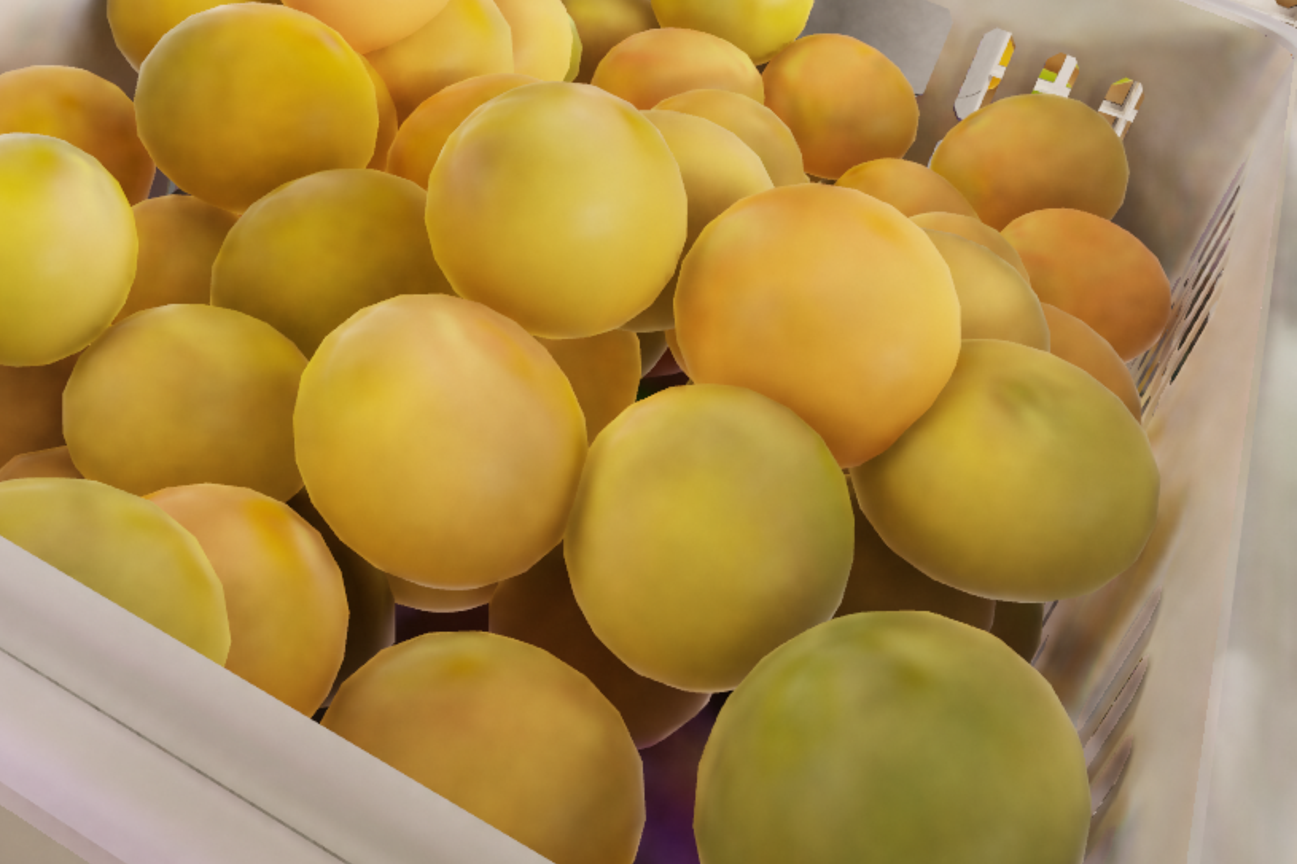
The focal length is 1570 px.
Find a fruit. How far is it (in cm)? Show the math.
Pixel: (412, 447)
Opposite edges: (296, 401), (580, 480)
Apparent span = √((580 - 296)² + (480 - 401)²) = 295 px
Actual span ≈ 5.7 cm
Depth = focal length · actual span / apparent span = 1570 · 5.7 / 295 = 30.3 cm
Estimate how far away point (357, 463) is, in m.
0.29
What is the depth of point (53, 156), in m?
0.33
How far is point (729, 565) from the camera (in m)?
0.29
